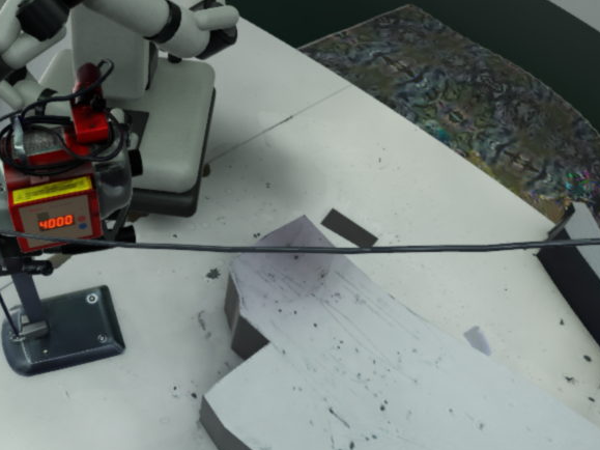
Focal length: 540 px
Not the pixel distance, the real one: how far is the black power cord at (193, 247) from the surface at (302, 177)?
(A) 19.9 centimetres (B) 9.1 centimetres (C) 95.4 centimetres (D) 43.6 centimetres
-> (C) 95.4 centimetres
Camera-wise, the black power cord at (193, 247) or the surface at (135, 199), which is closer?
(A) the surface at (135, 199) (B) the black power cord at (193, 247)
-> (B) the black power cord at (193, 247)
Looking at this photo, is the surface at (543, 337) or the surface at (9, 100) farther from where the picture was taken?
(A) the surface at (9, 100) (B) the surface at (543, 337)
-> (B) the surface at (543, 337)
Say the depth of the surface at (410, 303).
(A) 58.5 centimetres (B) 26.8 centimetres (C) 127.7 centimetres
-> (C) 127.7 centimetres
What's the 3D distance the surface at (543, 337) to the surface at (9, 100)?
(A) 212.7 centimetres (B) 136.1 centimetres
-> (B) 136.1 centimetres
Compare the depth of the surface at (302, 177) and the surface at (303, 308); which is closer to the camera?
(A) the surface at (302, 177) (B) the surface at (303, 308)
-> (B) the surface at (303, 308)
Report the depth value at the surface at (255, 282).
(A) 48.2 centimetres (B) 105.5 centimetres
-> (B) 105.5 centimetres
